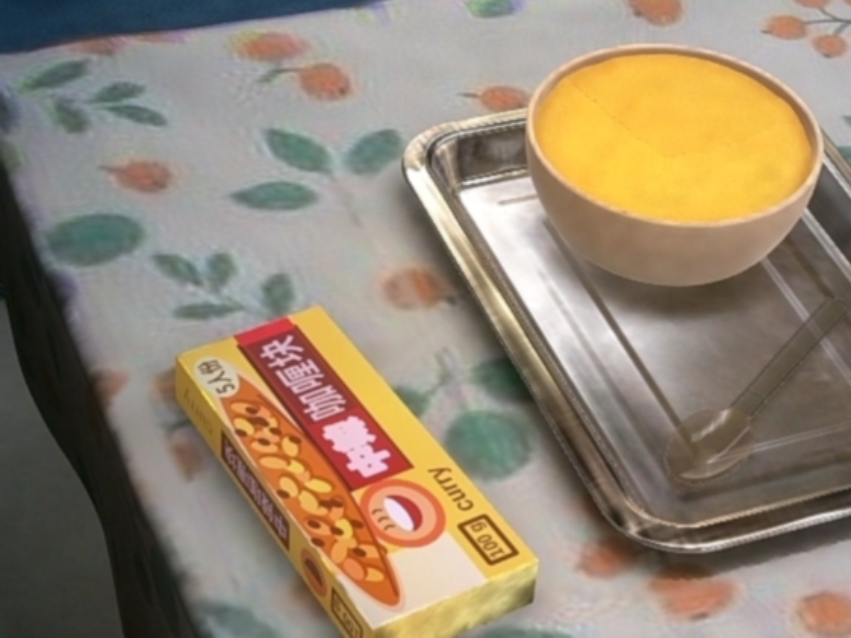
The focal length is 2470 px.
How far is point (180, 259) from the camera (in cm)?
96.6
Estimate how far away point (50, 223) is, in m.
0.975
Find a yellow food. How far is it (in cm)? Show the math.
Location: (700, 112)
Edges: (599, 106), (788, 106)
Span in the image = 788 − 599 = 189 px
True span ≈ 7.6 cm
Depth = focal length × true span ÷ span in the image = 2470 × 7.6 ÷ 189 = 99.3 cm
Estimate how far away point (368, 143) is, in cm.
103.7
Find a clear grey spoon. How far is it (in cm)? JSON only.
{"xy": [715, 434], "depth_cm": 91.6}
